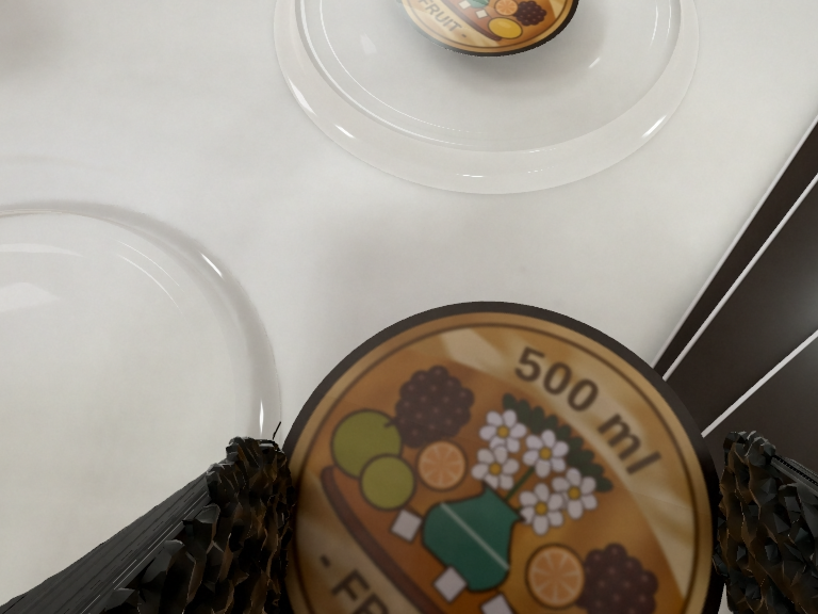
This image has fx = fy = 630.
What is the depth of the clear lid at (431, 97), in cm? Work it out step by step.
Real size ~ 13.3 cm
Opposite edges: (294, 97), (683, 97)
Apparent size = 683 - 294 = 389 px
Distance = focal length * real size / apparent size = 630 * 13.3 / 389 = 21.5 cm
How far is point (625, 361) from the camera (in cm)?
9.7
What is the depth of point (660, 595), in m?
0.086
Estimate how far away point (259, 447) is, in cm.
7.8
